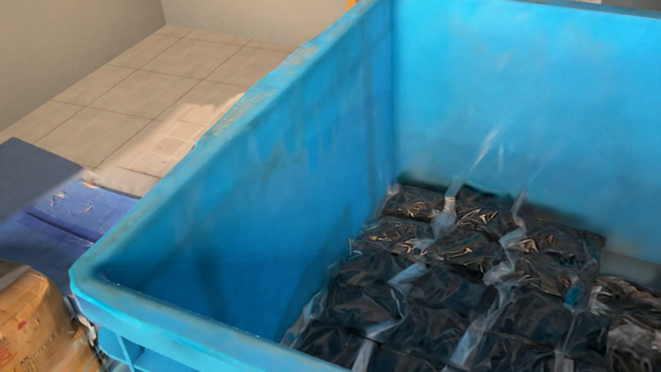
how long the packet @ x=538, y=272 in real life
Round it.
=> 3 in.
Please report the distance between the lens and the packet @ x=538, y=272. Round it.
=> 24 in.
